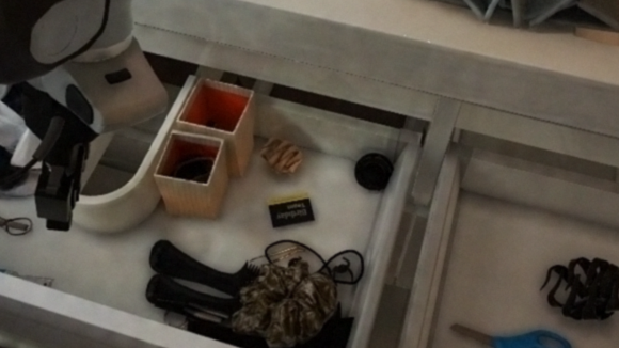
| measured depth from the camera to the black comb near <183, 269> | 745 millimeters. |
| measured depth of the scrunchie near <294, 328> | 657 millimeters. |
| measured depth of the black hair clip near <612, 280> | 708 millimeters. |
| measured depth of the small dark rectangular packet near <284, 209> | 793 millimeters. |
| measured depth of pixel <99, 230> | 771 millimeters. |
